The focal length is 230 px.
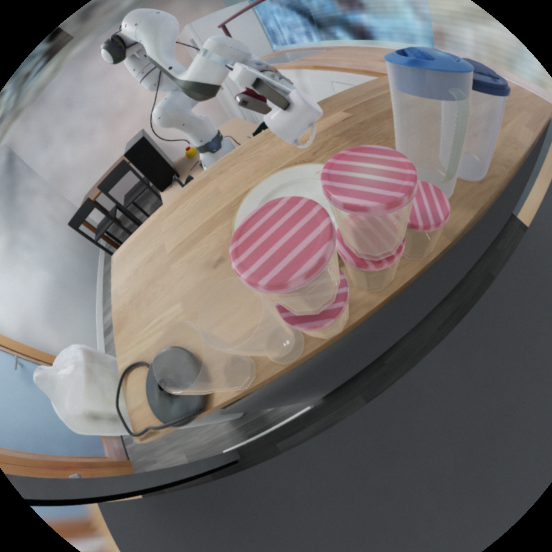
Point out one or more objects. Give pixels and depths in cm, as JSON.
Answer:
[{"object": "white cup", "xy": [283, 124], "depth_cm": 34.8}, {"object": "clear container", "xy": [222, 311], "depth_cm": 24.5}]

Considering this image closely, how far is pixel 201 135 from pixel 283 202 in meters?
0.775

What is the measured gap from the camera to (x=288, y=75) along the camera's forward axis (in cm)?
120.9

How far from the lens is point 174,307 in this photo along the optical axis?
1.459 ft

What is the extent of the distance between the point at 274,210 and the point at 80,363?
639 millimetres

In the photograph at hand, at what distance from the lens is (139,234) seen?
2.139 ft

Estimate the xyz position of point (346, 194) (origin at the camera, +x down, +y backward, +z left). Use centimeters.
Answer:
(-6.1, -16.3, -5.3)

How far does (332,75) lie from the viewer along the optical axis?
2.961 feet

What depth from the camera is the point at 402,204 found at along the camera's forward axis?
149 millimetres

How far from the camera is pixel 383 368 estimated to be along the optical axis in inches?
39.84

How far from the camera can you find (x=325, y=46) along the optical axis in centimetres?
129.1

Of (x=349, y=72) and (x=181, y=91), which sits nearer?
(x=181, y=91)

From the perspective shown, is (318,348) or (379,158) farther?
(318,348)

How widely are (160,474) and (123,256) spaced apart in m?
0.813

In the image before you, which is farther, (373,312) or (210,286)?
(210,286)

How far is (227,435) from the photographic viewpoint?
1123 mm

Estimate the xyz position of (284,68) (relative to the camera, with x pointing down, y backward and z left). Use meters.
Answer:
(-1.468, -1.182, -0.049)

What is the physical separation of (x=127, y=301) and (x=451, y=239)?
71.7cm
